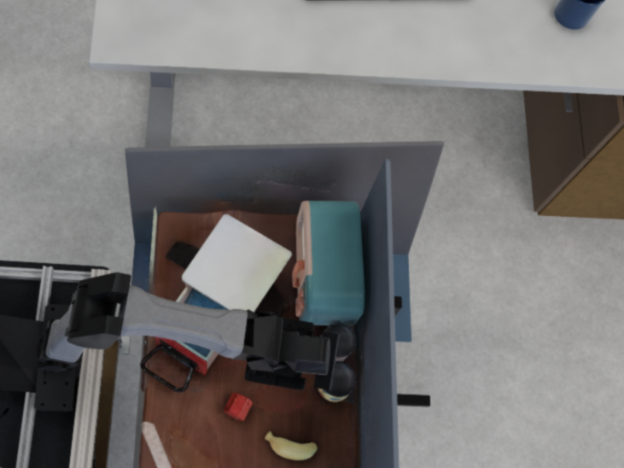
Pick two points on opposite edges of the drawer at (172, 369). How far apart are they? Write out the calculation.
Physical size ~ 8.7 cm
Edges: (164, 385), (186, 345)
Size in pixels = sqrt((186 - 164)**2 + (385 - 345)**2) = 46 px
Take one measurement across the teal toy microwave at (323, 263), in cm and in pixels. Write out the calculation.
Physical size ~ 12.0 cm
Edges: (296, 263), (362, 263)
Size in pixels = 362 - 296 = 66 px
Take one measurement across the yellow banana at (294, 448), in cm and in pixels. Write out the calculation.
Physical size ~ 8.3 cm
Edges: (269, 442), (314, 454)
Size in pixels = sqrt((314 - 269)**2 + (454 - 442)**2) = 47 px
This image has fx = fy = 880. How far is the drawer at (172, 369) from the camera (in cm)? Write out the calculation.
Distance = focal length * physical size / size in pixels = 880 * 8.7 / 46 = 166.4 cm
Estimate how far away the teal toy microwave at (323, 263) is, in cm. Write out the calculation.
Distance = focal length * physical size / size in pixels = 880 * 12.0 / 66 = 160.0 cm
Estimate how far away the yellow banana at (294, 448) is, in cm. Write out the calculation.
Distance = focal length * physical size / size in pixels = 880 * 8.3 / 47 = 155.4 cm
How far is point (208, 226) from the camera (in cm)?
177.1
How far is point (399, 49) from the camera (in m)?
1.857
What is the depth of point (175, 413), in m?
1.639
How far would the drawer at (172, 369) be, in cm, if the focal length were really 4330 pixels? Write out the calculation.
Distance = focal length * physical size / size in pixels = 4330 * 8.7 / 46 = 818.9 cm
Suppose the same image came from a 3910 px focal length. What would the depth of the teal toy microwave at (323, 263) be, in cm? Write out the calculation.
Distance = focal length * physical size / size in pixels = 3910 * 12.0 / 66 = 710.9 cm
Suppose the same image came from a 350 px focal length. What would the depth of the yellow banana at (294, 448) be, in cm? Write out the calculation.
Distance = focal length * physical size / size in pixels = 350 * 8.3 / 47 = 61.8 cm
